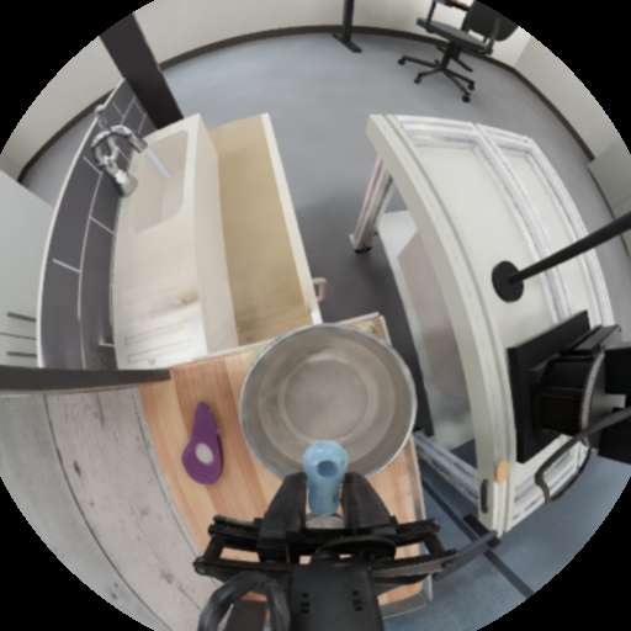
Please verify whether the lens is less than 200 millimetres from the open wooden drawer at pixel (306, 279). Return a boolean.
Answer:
False
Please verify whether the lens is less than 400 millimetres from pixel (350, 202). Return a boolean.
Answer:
False
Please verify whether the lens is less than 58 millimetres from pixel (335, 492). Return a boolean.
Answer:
False
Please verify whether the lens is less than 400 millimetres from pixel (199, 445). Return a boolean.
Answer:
True
